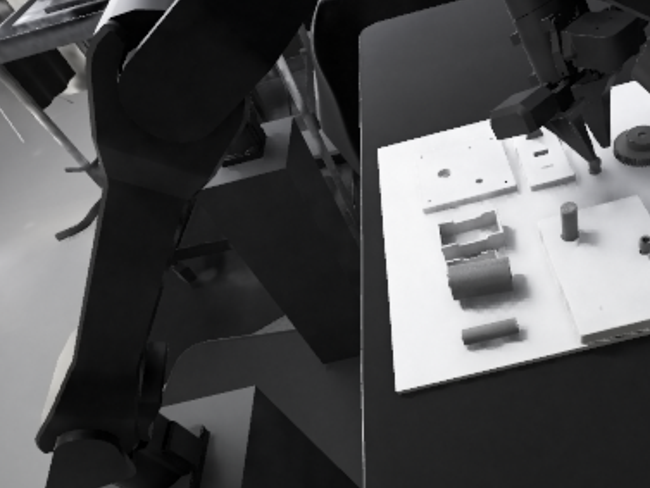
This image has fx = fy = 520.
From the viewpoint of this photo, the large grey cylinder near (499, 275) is 45 cm away.
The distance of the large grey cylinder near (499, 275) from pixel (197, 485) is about 32 cm.
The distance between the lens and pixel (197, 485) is 46 cm.
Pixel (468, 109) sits 73 cm from the camera.
